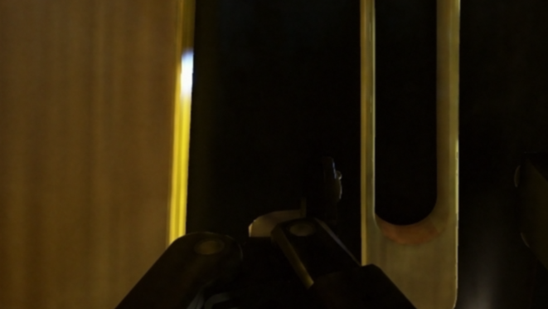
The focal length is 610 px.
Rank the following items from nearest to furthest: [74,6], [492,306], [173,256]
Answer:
1. [173,256]
2. [74,6]
3. [492,306]

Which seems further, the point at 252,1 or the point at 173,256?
the point at 252,1

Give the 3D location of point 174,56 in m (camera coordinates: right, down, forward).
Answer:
(-0.026, -0.025, 0.159)

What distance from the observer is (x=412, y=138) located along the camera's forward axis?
17.7 centimetres

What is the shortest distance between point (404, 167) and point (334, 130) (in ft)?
0.076

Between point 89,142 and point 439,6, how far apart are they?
0.101 meters

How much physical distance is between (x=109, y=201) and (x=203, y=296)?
71 mm

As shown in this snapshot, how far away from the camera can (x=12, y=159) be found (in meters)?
0.167

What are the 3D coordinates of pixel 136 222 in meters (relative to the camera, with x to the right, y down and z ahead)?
(-0.038, 0.018, 0.168)

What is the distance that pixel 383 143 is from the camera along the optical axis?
0.585 ft

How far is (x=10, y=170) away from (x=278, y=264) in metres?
0.090

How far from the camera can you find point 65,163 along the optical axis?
0.545ft

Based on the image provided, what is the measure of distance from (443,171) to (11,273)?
0.124 meters

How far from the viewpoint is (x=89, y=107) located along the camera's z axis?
0.163 metres

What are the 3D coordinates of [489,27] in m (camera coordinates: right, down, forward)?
(0.061, -0.035, 0.170)

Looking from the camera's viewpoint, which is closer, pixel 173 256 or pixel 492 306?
pixel 173 256

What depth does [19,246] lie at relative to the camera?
17.1 centimetres

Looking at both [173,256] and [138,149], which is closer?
[173,256]

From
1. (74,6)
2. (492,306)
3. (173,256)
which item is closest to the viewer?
(173,256)

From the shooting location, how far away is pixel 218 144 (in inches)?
7.16

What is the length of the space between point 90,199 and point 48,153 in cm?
1.7

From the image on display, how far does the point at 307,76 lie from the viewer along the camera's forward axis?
17.6 centimetres

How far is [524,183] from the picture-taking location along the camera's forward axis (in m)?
0.156
